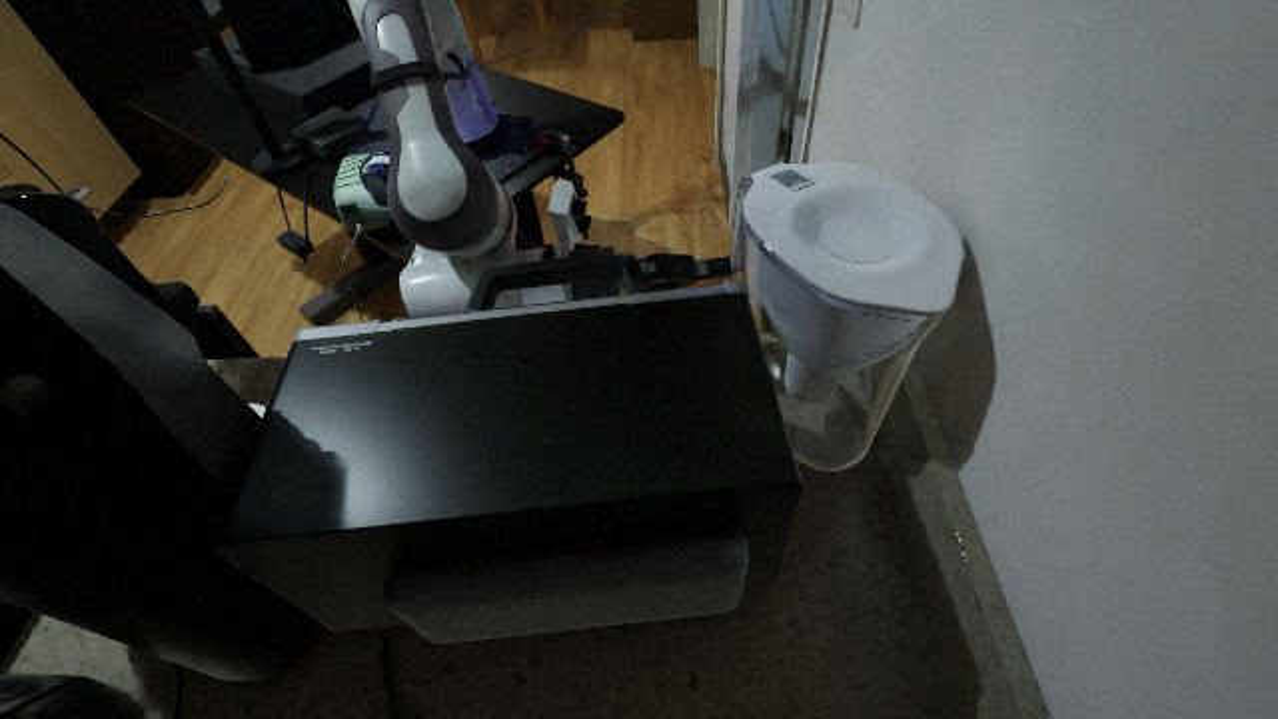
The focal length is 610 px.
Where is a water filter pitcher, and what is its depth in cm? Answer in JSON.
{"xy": [811, 208], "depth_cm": 50.2}
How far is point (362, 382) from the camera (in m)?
0.47
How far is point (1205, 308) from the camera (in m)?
0.27
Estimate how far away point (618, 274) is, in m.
0.55
